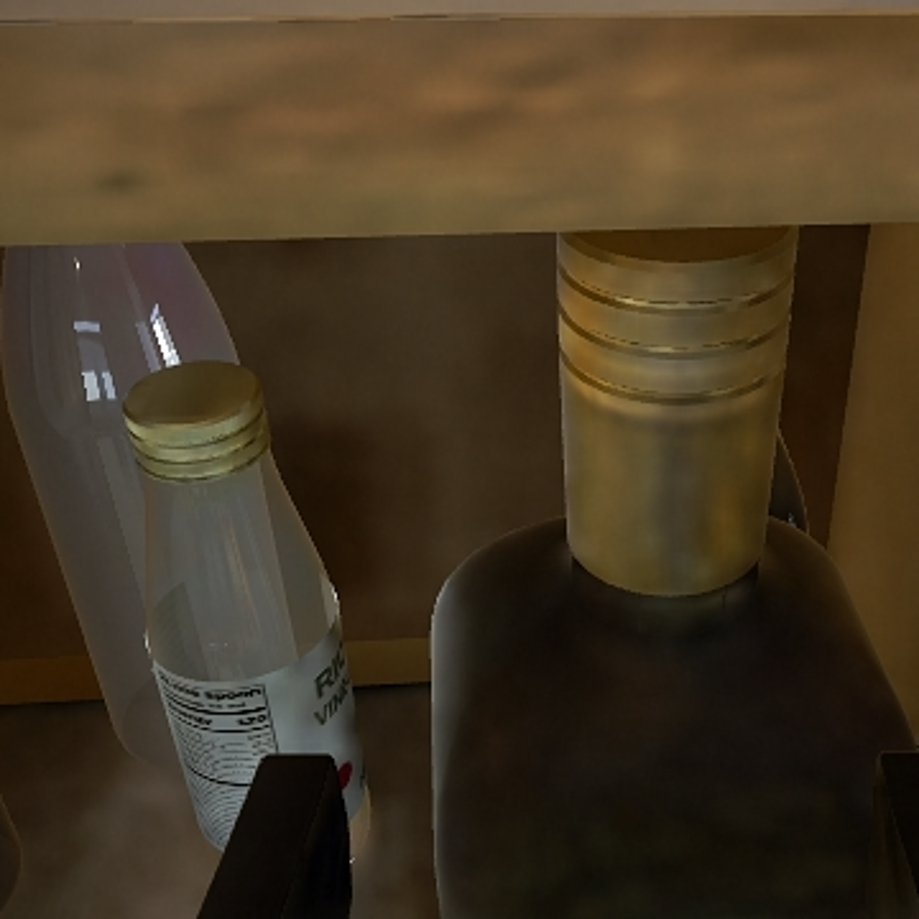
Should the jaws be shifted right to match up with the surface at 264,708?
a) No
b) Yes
a
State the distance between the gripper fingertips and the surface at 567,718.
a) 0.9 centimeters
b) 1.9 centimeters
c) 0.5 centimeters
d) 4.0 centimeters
d
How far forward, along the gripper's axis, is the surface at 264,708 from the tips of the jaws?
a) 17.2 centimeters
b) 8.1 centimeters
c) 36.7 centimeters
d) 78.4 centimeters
a
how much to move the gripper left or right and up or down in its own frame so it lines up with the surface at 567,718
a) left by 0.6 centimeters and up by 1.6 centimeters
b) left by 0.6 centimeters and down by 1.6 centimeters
b
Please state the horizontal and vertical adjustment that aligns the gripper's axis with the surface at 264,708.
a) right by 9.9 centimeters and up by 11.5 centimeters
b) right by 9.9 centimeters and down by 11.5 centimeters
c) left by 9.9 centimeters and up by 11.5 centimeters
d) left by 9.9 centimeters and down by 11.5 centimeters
d
